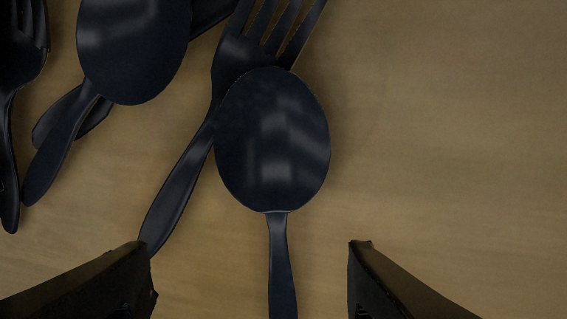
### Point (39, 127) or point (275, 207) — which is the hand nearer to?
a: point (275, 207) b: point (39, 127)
a

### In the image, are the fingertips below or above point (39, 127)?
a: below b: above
a

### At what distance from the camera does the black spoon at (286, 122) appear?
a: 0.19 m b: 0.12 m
b

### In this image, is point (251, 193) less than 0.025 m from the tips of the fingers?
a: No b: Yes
a

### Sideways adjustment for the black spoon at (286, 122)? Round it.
0.01 m right

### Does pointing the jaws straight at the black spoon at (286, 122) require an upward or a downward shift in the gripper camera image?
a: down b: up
b

